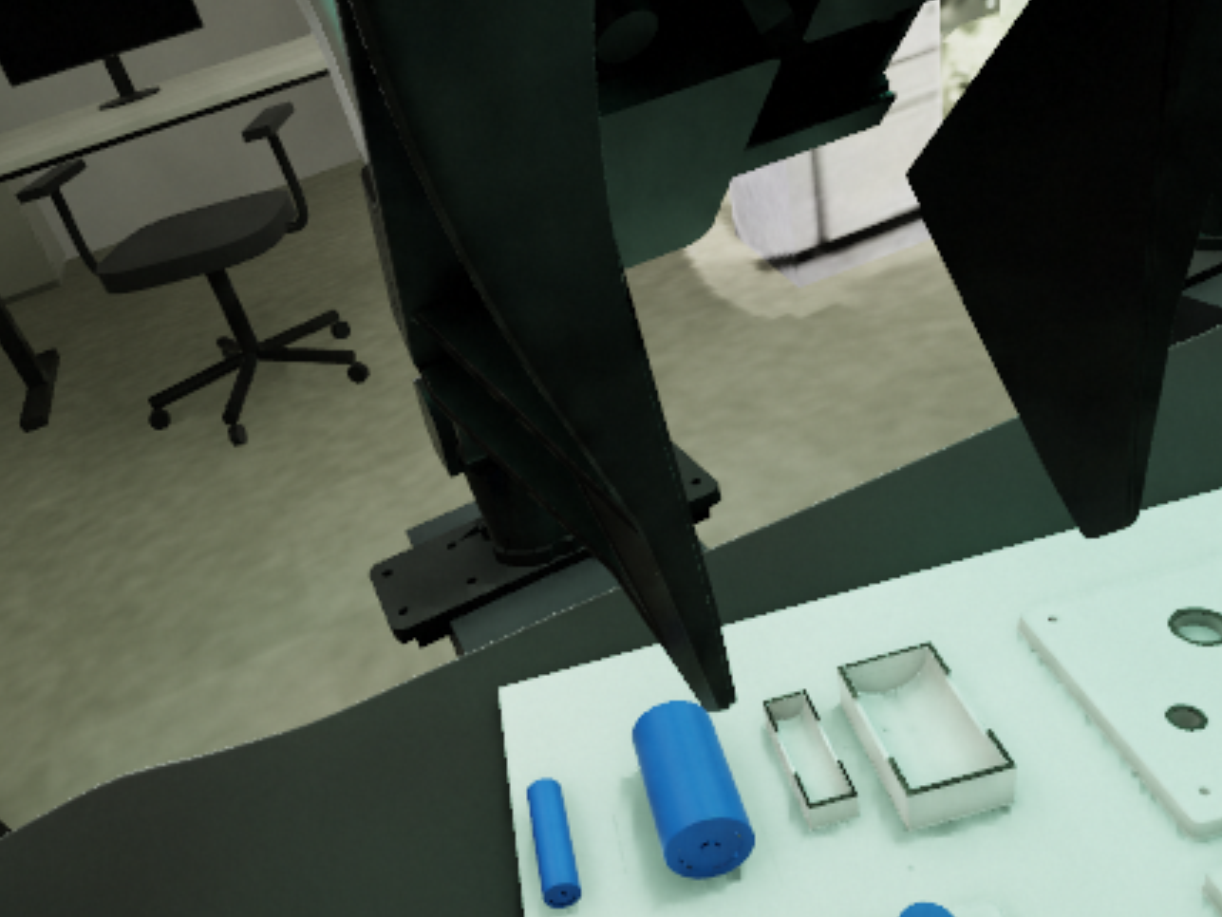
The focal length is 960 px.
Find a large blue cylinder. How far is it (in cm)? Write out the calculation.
Position in the image: (707, 821)
Opposite edges: (661, 703), (719, 877)
Size in the image = √((719 - 661)² + (877 - 703)²) = 183 px
Actual size ≈ 6.6 cm
Distance from the camera = focal length · actual size / size in the image = 960 · 6.6 / 183 = 34.6 cm
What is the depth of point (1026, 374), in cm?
17.2
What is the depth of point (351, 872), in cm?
39.7
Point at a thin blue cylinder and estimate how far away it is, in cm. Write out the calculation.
Position in the image: (545, 798)
Opposite edges: (543, 777), (563, 908)
Size in the image = √((563 - 543)² + (908 - 777)²) = 133 px
Actual size ≈ 5.0 cm
Distance from the camera = focal length · actual size / size in the image = 960 · 5.0 / 133 = 36.1 cm
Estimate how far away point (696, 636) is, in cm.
14.1
